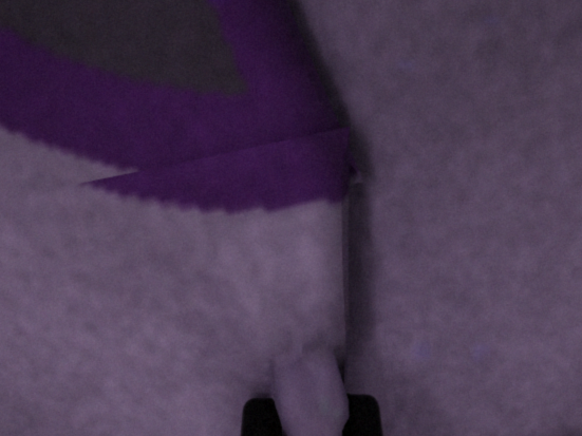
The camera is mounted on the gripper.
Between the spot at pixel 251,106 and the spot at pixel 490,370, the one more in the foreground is the spot at pixel 251,106.
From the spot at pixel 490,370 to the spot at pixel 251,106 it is 2.8 inches.
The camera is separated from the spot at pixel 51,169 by 4.0 inches.
